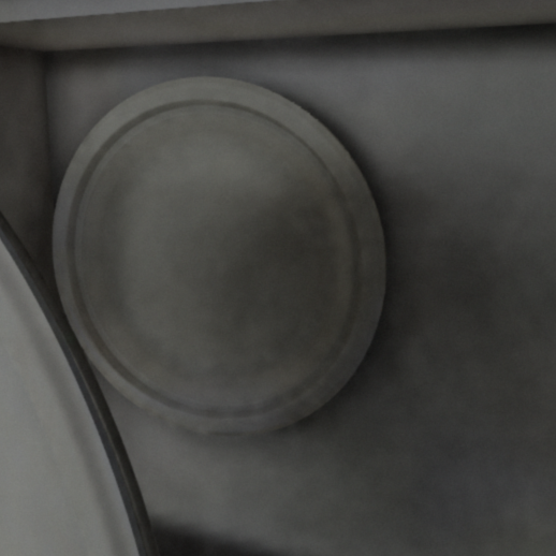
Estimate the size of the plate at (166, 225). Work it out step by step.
True size ≈ 17.4 cm
Edge pixels: (219, 77), (219, 435)
Apparent size = 435 - 77 = 358 px
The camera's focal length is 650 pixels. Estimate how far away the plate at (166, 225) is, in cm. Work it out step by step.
Distance from the camera = focal length * true size / apparent size = 650 * 17.4 / 358 = 31.6 cm
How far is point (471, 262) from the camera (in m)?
0.281
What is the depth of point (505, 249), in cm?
27.4
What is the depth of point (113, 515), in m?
0.080
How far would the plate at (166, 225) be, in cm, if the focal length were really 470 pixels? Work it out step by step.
Distance from the camera = focal length * true size / apparent size = 470 * 17.4 / 358 = 22.8 cm
